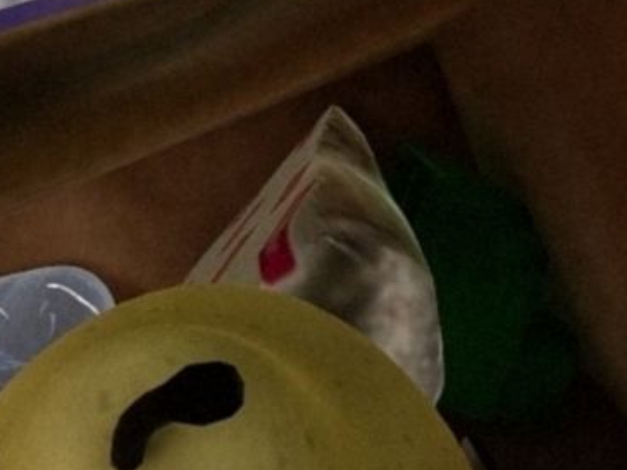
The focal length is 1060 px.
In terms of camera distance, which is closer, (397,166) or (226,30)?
(226,30)

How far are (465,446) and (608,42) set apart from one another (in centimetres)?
6.6

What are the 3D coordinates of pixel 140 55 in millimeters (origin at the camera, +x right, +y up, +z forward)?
(-13, 13, 77)

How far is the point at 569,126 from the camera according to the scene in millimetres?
207

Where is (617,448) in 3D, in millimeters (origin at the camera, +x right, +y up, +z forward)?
(73, -51, 267)

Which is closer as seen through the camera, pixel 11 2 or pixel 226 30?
pixel 226 30

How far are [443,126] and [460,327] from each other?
0.08 metres

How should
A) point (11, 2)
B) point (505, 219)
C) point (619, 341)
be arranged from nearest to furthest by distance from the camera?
1. point (619, 341)
2. point (505, 219)
3. point (11, 2)

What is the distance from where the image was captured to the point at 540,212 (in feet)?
0.87

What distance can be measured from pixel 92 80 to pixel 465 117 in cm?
24.9

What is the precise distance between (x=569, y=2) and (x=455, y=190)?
0.09m

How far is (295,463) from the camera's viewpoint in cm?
9.6

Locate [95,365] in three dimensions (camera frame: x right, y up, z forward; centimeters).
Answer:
(-2.1, -1.2, 10.0)

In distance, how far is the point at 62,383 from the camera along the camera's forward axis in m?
0.10

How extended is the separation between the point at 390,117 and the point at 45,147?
23.6 centimetres

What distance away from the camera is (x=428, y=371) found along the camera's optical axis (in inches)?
7.57

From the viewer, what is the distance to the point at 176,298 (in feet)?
0.44

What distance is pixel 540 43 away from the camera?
210 mm

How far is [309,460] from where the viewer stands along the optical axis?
9.8 centimetres

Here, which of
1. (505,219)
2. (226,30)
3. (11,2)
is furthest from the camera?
(11,2)

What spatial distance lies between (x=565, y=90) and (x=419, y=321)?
5.3cm

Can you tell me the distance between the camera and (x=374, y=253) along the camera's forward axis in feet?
0.59
